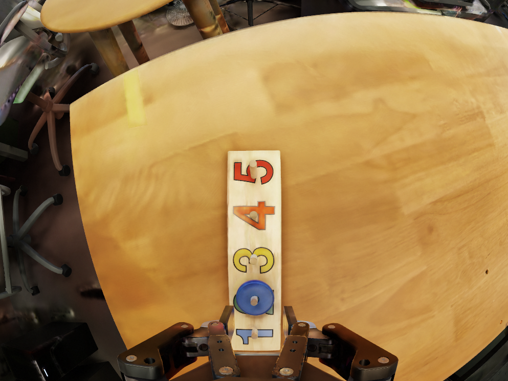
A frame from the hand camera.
My camera shows pixel 372,140; should I move up or down in this frame to point straight at it?
=> Up
remaining fingertip advance to pixel 185,80? (Unit: mm)
=> About 67 millimetres
How much lateral travel brings the tool tip in line with pixel 185,80? (Unit: mm)
=> Left by 93 millimetres
